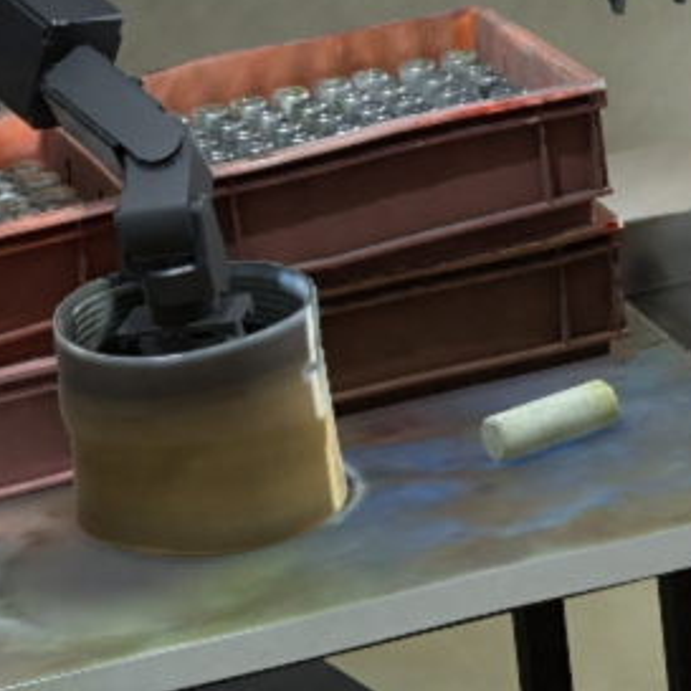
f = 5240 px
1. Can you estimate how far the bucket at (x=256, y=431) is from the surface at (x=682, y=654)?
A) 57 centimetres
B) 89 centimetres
B)
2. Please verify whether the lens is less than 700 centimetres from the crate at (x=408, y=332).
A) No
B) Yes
B)
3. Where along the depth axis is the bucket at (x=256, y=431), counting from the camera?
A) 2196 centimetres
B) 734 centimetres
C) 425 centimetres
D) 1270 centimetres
C)
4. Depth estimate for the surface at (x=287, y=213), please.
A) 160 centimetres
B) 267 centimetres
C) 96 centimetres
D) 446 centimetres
D)
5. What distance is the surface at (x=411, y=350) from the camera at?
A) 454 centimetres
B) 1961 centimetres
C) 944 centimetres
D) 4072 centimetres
A)
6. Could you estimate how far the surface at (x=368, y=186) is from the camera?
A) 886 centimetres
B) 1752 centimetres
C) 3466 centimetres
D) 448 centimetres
D)
